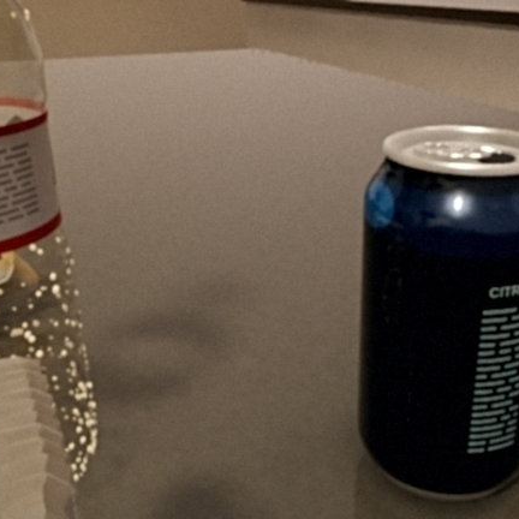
[request] Estimate the left/right move needed to align the gripper with the dark blue soda can at 485,189.
[reply] right: 4.7 cm
[request] How far apart sideways are the gripper tips and the spot at pixel 475,377, and in what direction?
[reply] right: 4.8 cm
[request] tell me up or down in the wrist image to point at the dark blue soda can at 485,189
[reply] up
[request] The gripper must shift which way to line up with the spot at pixel 194,443, left or right?
[reply] left
[request] How much reach is still needed along the approach axis to get level with the dark blue soda can at 485,189?
[reply] ~4.2 cm
